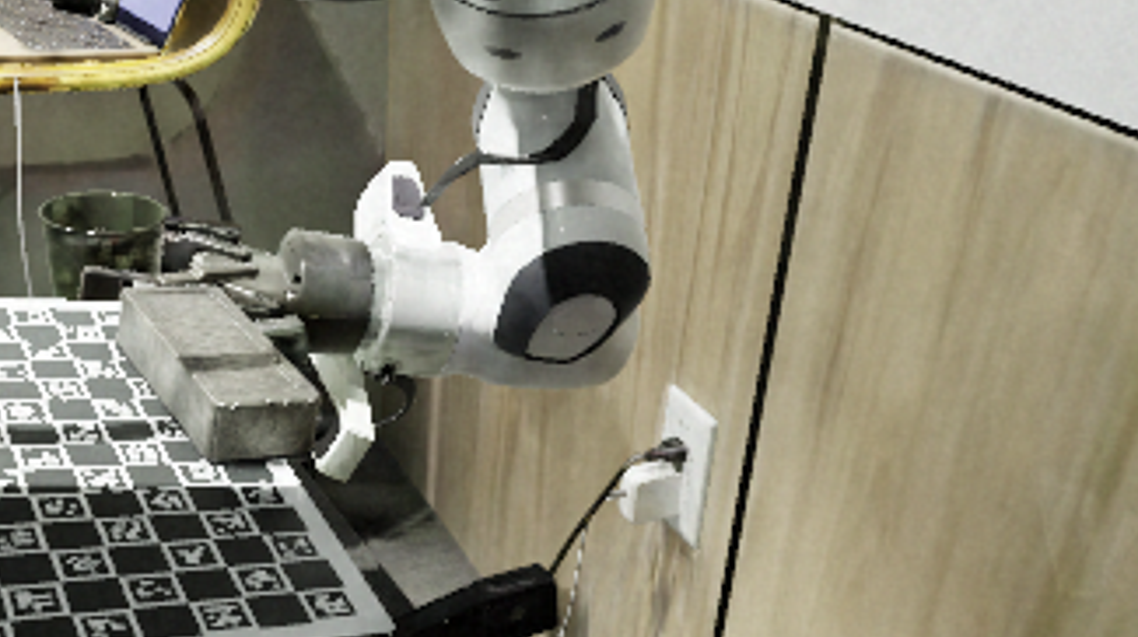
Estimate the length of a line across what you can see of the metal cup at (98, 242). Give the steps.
Actual size ≈ 6.6 cm
Edges: (46, 251), (164, 231)
Size in pixels = √((164 − 46)² + (251 − 231)²) = 120 px
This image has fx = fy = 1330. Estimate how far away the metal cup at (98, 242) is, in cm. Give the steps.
Distance = focal length × actual size / size in pixels = 1330 × 6.6 / 120 = 73.2 cm
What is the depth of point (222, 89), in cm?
180.1
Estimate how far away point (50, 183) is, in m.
1.759
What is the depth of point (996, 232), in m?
0.904
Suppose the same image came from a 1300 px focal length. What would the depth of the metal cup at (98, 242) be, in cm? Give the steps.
Distance = focal length × actual size / size in pixels = 1300 × 6.6 / 120 = 71.5 cm
